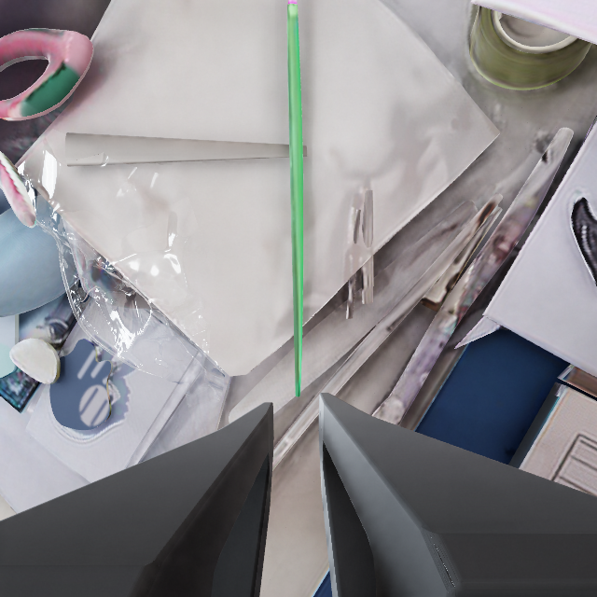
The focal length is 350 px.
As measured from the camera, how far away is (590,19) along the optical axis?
0.087 meters

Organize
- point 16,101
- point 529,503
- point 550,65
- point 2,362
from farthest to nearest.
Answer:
1. point 2,362
2. point 550,65
3. point 16,101
4. point 529,503

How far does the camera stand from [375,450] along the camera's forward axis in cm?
4.4

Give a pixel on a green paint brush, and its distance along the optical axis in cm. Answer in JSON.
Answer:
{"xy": [295, 113], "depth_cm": 11.2}

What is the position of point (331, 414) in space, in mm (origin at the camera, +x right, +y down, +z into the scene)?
(7, 23, 68)

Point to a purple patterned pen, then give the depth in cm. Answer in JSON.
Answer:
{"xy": [412, 381], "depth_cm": 13.1}

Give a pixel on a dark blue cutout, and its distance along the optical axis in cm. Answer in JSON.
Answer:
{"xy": [80, 396], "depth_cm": 15.4}

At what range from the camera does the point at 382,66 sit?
4.80 inches

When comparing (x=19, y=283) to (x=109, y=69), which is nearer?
(x=109, y=69)

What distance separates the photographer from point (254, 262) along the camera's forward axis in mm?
117

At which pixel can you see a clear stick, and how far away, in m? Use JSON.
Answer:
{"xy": [279, 454], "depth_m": 0.141}

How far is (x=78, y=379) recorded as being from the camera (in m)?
0.154

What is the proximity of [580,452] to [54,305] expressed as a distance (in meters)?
0.218

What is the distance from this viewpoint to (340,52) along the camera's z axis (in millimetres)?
120

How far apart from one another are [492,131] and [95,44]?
0.142 metres

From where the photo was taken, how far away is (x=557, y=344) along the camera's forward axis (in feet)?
0.407

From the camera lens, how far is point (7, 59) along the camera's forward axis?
104mm

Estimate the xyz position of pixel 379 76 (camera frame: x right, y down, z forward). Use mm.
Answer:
(28, -77, 122)

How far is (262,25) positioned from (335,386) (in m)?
0.130

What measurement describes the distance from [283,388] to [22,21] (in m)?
0.164

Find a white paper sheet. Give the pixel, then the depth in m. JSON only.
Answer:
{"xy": [485, 323], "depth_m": 0.131}

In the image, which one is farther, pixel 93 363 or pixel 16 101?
pixel 93 363
